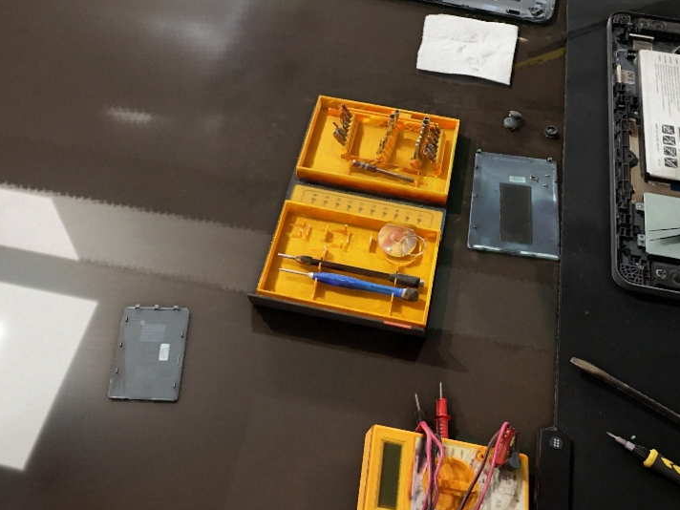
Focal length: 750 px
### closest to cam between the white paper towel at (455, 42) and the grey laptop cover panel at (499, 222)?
grey laptop cover panel

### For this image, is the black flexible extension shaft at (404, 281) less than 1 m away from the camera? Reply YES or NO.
YES

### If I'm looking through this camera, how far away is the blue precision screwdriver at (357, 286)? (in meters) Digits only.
0.649

